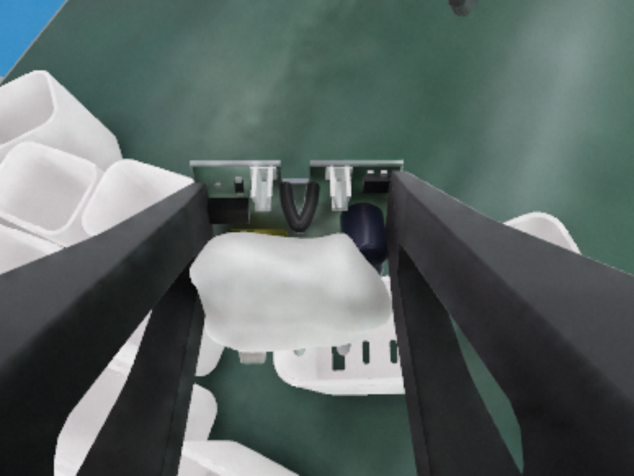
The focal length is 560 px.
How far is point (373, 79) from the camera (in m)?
0.26
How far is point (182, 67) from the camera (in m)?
0.28
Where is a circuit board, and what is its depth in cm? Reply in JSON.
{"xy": [325, 275], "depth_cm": 8.9}
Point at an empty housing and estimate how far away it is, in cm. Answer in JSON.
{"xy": [48, 179], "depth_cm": 23.2}
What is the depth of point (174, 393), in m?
0.08
